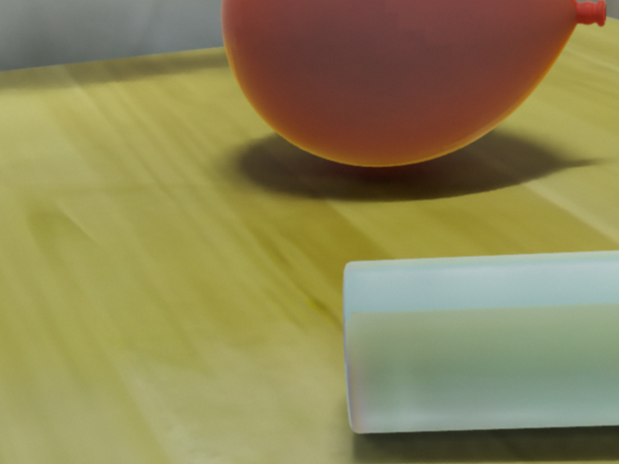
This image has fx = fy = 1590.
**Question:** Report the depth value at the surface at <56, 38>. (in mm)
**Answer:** About 968 millimeters

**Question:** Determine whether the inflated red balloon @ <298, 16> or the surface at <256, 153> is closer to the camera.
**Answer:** The inflated red balloon @ <298, 16>

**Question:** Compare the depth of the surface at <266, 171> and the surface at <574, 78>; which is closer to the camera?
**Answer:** The surface at <266, 171>

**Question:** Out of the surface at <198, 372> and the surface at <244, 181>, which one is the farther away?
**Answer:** The surface at <244, 181>

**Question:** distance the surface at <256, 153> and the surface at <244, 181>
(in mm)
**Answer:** About 45 millimeters

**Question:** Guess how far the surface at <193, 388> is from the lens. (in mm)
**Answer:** About 483 millimeters

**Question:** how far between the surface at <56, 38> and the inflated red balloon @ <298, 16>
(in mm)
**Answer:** About 366 millimeters

